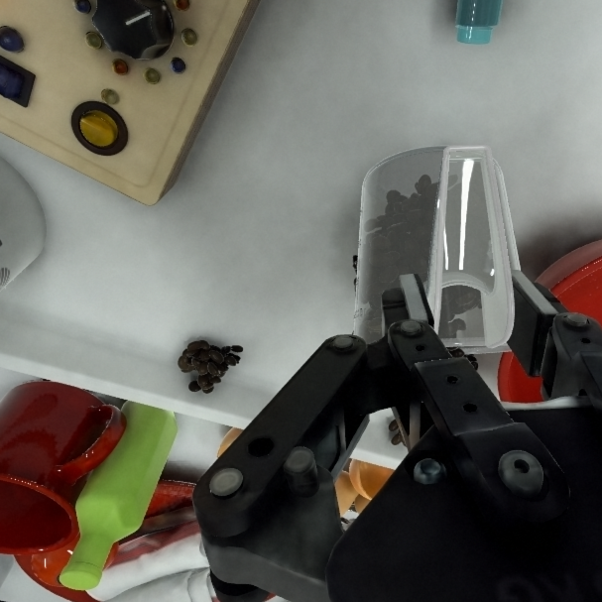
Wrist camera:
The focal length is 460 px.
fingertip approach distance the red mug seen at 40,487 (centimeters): 5.0
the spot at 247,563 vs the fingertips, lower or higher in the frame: lower
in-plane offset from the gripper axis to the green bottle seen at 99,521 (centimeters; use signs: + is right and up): [-19.1, -16.9]
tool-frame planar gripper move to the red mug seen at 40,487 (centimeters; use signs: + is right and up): [-22.2, -14.6]
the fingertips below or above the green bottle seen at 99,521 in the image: above
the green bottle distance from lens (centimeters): 27.9
